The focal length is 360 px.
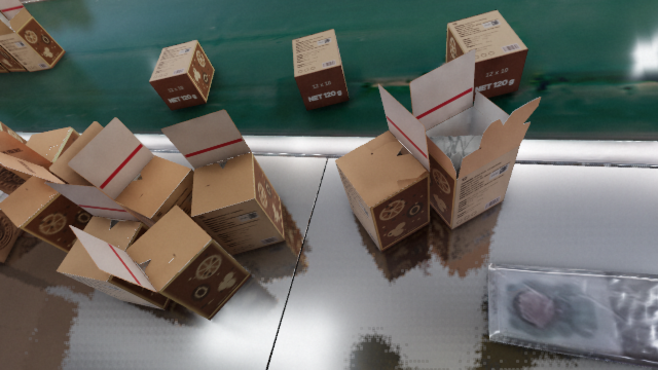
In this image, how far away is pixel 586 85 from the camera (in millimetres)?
498

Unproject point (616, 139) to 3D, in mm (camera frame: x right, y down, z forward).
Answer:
(354, -56, 439)

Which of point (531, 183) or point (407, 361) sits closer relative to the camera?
point (407, 361)

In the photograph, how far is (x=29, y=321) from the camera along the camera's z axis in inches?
19.02

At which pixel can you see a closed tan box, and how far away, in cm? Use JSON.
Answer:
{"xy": [312, 54], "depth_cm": 56.5}

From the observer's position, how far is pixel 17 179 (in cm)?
61.6

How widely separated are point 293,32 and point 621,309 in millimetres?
699

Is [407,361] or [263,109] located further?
[263,109]

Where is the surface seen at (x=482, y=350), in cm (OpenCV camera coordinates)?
(14.8, 16.0, 34.3)

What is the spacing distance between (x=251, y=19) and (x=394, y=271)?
689 millimetres

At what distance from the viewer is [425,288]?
15.33 inches

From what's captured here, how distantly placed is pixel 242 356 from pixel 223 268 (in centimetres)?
9.8

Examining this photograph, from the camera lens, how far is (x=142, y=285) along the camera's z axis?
0.327 m

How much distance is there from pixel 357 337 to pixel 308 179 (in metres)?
0.226

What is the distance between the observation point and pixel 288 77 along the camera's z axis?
26.23 inches

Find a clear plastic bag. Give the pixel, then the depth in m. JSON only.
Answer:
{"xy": [524, 295], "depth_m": 0.357}

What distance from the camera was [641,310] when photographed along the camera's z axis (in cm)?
32.8

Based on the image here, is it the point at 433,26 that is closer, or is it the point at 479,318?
the point at 479,318

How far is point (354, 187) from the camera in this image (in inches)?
14.14
